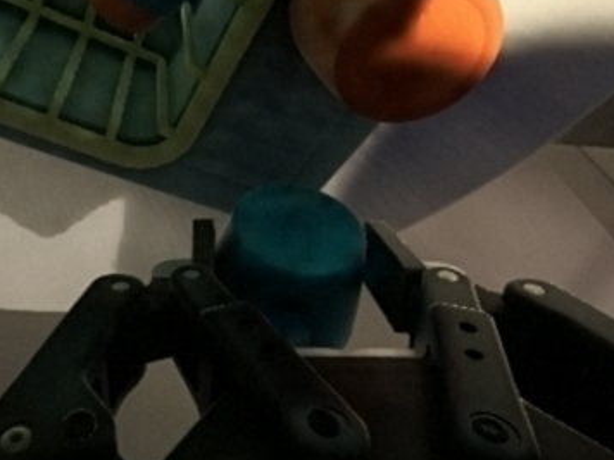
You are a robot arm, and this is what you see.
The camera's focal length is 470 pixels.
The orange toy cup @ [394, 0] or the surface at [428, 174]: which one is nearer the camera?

The orange toy cup @ [394, 0]

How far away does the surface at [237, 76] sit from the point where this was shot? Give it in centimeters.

17.6 cm

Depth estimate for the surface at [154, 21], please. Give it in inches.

6.9 in

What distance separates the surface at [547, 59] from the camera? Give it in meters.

0.320 m

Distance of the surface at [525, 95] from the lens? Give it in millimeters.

337 mm

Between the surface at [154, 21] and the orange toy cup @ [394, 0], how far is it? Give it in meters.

0.101 m

